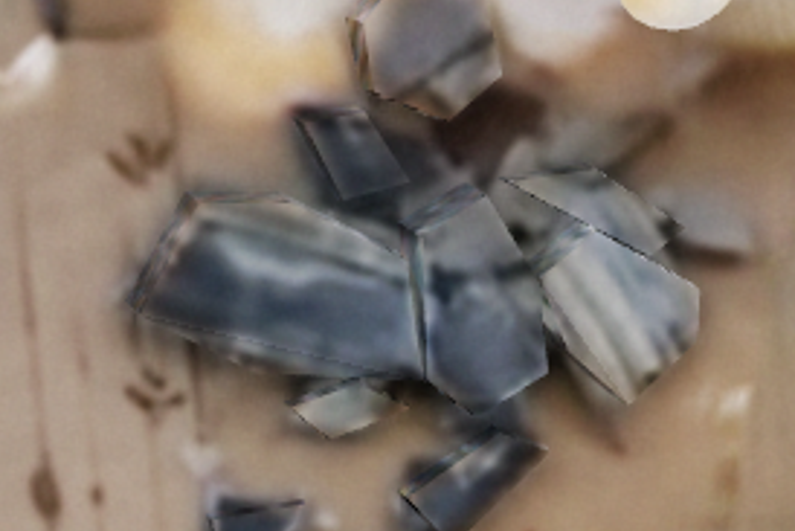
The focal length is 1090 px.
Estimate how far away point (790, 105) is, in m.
0.34
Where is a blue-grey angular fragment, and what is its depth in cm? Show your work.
Pixel: (311, 309)
Opposite edges: (162, 230), (420, 358)
Size in the image = sqrt((420 - 162)^2 + (358 - 230)^2) = 288 px
Physical size ≈ 8.5 cm
Distance from the camera = focal length * physical size / size in the image = 1090 * 8.5 / 288 = 32.2 cm
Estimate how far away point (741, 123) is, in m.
0.34
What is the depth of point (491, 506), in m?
0.33
